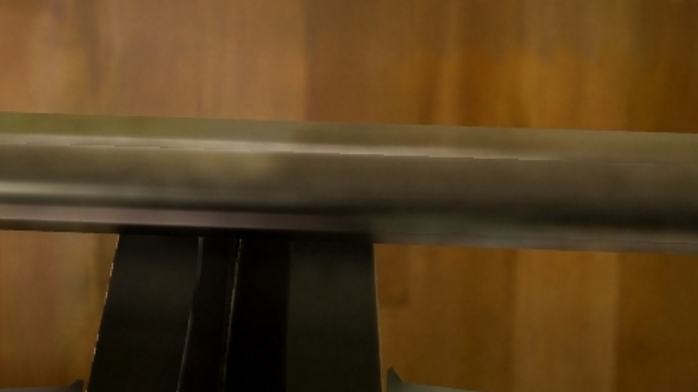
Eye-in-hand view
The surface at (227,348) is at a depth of 9cm.
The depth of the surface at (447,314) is 90cm.
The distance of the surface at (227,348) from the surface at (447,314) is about 82cm.
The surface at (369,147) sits 9cm from the camera.
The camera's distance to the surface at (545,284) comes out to 90cm.
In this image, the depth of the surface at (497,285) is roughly 90cm.
